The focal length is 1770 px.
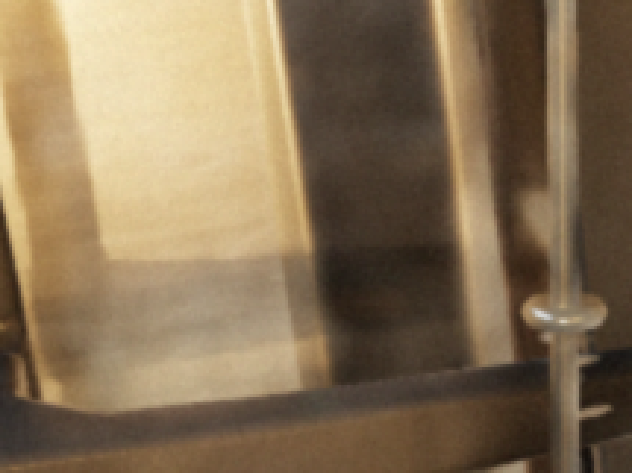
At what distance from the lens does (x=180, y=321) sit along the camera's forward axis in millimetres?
234

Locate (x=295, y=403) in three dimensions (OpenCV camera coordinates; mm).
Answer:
(-2, 15, 161)

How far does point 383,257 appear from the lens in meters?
0.230

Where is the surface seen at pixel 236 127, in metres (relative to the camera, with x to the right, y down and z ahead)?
(-0.010, -0.014, 0.229)

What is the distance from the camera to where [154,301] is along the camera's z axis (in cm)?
23.3

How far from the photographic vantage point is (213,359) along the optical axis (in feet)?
0.775

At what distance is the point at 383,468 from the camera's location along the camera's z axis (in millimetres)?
161

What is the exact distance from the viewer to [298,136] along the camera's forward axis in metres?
0.230

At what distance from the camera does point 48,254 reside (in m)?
0.230

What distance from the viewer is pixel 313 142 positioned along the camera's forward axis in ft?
0.754

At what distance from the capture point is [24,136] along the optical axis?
8.90 inches
